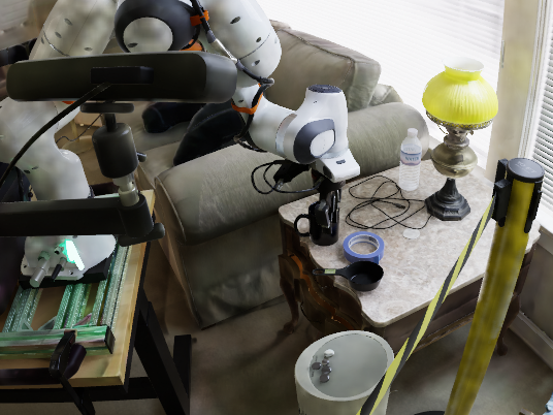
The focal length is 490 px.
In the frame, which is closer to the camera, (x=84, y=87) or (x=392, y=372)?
(x=84, y=87)

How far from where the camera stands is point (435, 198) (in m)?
1.373

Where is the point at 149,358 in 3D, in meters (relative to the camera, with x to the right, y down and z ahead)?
(-0.328, 0.386, 1.191)

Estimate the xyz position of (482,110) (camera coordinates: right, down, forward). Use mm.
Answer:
(499, -239, 1111)

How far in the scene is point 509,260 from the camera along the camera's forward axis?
0.761 m

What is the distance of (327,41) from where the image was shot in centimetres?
172.5

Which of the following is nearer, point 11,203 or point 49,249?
point 11,203

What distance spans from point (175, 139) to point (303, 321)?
936 millimetres

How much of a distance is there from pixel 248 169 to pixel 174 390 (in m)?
0.664

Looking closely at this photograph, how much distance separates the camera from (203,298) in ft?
5.644

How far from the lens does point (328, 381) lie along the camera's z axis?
0.763 meters

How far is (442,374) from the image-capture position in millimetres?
1547

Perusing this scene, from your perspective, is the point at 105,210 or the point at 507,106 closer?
the point at 105,210

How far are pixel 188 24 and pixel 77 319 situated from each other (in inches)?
24.09

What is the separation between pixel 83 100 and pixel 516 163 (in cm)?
64.7

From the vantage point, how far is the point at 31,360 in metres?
0.846

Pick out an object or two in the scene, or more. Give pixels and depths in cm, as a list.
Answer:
- yellow table lamp (456, 102): 111.4 cm

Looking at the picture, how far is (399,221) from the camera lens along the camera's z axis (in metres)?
1.355
